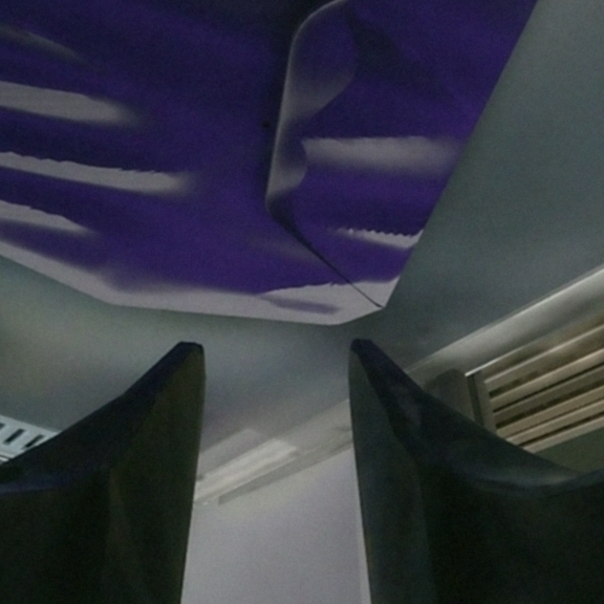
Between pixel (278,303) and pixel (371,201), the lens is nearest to pixel (371,201).
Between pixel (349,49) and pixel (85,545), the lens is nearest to pixel (85,545).
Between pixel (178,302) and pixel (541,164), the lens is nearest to pixel (541,164).
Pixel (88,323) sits 10.6 inches from the camera.
